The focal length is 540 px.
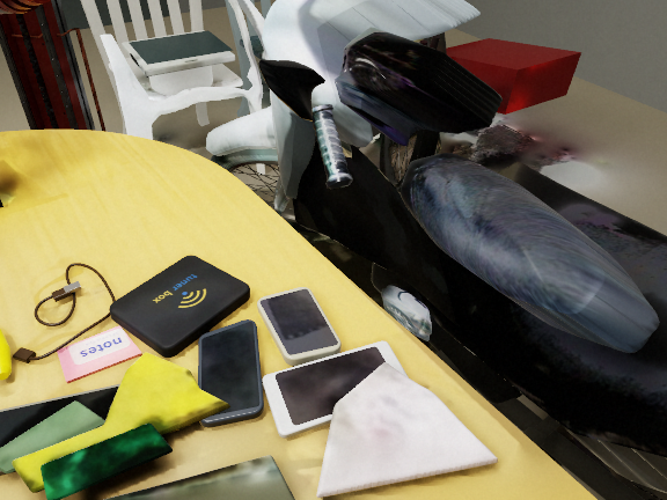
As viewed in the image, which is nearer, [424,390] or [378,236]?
[424,390]

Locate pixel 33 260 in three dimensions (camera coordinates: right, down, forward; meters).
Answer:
(-0.385, 0.014, 0.687)

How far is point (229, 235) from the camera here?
73.9cm

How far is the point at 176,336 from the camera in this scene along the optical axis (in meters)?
0.573

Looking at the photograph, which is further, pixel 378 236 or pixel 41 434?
pixel 378 236

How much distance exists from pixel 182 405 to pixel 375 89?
0.608 m

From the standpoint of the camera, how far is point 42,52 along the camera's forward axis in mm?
1312

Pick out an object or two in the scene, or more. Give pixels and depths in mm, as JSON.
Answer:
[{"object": "black phone", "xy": [229, 361], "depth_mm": 556}, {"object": "yellow duster", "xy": [181, 395], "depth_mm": 515}, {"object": "white folded sheet", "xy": [385, 404], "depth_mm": 508}, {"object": "black box", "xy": [161, 300], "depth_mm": 614}]

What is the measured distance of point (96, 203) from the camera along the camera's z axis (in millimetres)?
792

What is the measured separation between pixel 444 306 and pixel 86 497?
2.558 ft

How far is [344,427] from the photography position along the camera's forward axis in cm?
48.9

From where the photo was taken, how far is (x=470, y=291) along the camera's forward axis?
114.9 cm

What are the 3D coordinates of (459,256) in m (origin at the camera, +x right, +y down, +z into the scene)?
(0.193, 0.010, 0.840)

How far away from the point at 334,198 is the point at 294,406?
0.762m

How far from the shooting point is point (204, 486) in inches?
17.83

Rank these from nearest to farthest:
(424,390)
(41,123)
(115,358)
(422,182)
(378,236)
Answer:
(424,390), (115,358), (422,182), (378,236), (41,123)

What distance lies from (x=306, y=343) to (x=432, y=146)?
122.6 cm

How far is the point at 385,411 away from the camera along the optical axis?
502 mm
